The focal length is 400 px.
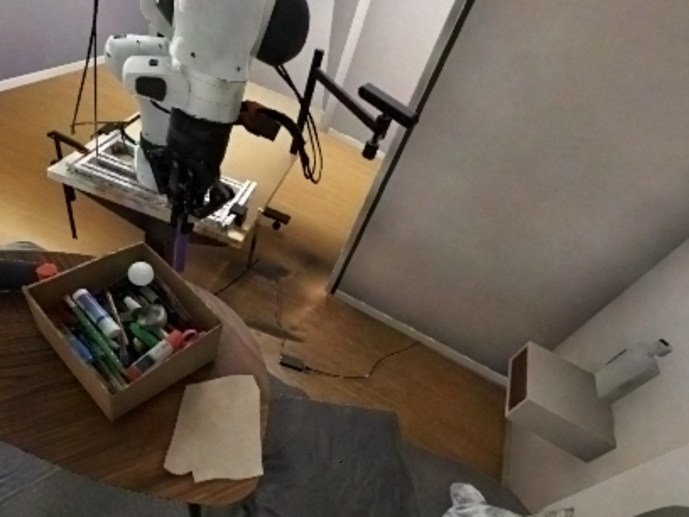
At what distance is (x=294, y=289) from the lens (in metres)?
2.22

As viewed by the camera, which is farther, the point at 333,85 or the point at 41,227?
the point at 41,227

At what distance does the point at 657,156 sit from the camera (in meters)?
1.49

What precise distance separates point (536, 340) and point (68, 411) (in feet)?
6.60

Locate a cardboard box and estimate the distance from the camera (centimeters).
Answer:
[103,276], 68.6 centimeters

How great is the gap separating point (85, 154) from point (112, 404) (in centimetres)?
98.7

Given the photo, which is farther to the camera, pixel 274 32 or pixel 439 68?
pixel 439 68

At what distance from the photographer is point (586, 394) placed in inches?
56.95

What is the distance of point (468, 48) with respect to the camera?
59.34 inches

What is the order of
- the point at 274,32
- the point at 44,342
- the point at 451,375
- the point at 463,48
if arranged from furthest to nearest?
1. the point at 451,375
2. the point at 463,48
3. the point at 44,342
4. the point at 274,32

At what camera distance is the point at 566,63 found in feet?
4.74

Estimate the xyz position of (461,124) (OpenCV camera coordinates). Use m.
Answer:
(0.442, -0.502, 1.636)

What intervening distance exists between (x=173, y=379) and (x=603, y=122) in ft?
5.24

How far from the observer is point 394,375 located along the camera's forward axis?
2.01 m

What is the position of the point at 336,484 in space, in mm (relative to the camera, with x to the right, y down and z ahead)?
(-24, 609, 1014)

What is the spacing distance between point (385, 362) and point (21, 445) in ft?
5.59

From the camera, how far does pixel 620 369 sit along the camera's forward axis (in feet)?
4.71

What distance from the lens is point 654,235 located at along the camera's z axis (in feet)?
5.32
